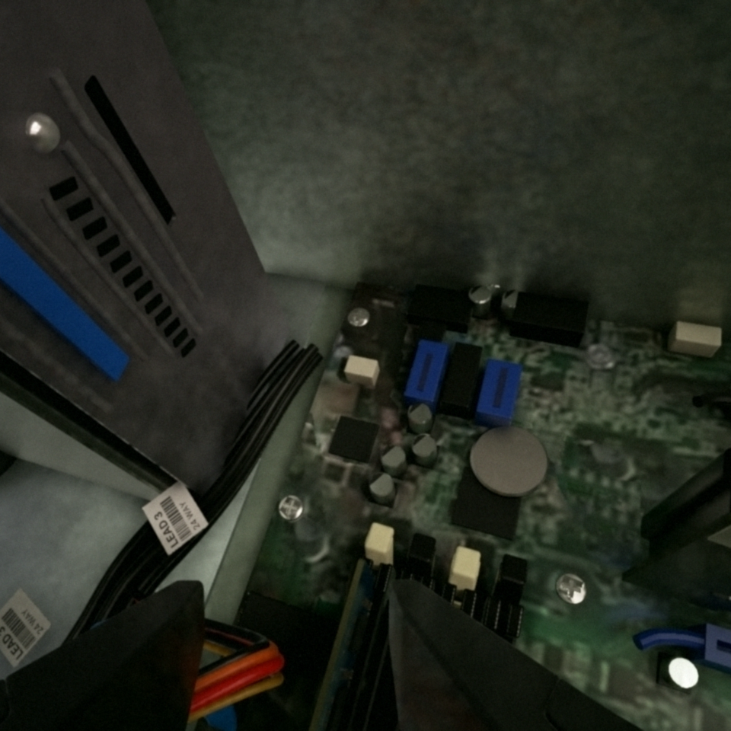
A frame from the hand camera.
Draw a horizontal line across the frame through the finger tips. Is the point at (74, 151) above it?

Yep.

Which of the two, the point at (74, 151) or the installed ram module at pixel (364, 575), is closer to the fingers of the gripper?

The installed ram module at pixel (364, 575).

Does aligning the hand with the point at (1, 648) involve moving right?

Nope.

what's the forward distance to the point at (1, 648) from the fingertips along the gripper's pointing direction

4.0 cm.

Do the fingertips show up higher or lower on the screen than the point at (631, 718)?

Higher.

